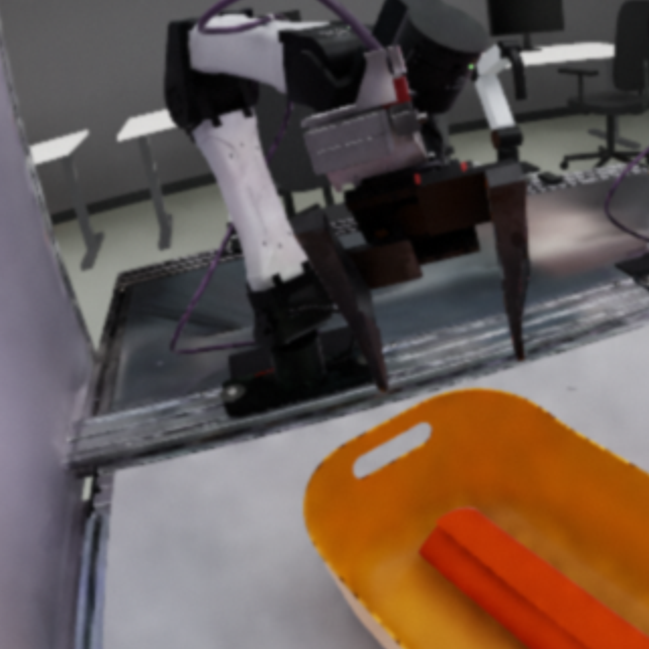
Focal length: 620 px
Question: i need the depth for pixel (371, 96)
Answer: ~304 mm.

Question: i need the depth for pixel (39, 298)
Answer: ~789 mm.

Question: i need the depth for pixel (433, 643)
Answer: ~432 mm.

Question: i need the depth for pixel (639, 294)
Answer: ~818 mm.

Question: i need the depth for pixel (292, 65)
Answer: ~453 mm.

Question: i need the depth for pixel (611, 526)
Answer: ~430 mm.

